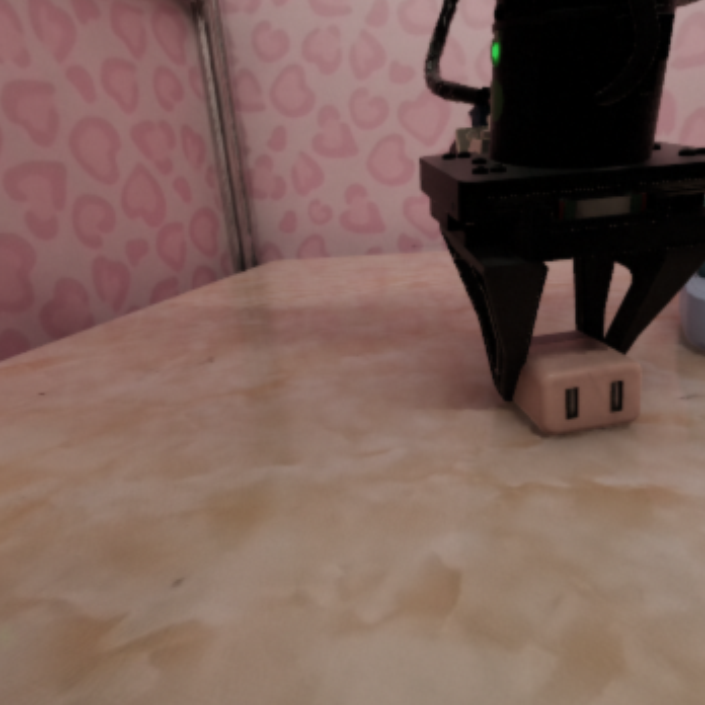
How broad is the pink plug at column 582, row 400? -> ~1.9 inches
